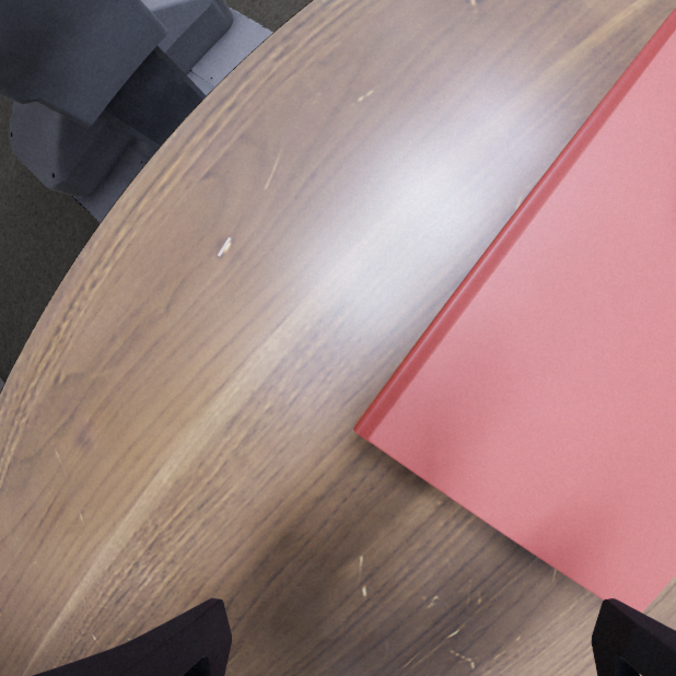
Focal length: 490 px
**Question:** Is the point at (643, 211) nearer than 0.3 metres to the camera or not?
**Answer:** yes

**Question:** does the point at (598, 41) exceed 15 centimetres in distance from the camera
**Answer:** yes

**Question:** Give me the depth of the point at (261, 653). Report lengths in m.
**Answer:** 0.227 metres

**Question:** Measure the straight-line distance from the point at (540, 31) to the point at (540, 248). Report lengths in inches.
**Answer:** 5.0 inches

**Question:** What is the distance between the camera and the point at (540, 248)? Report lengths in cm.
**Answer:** 16.3 centimetres

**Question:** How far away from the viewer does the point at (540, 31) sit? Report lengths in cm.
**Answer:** 19.2 centimetres

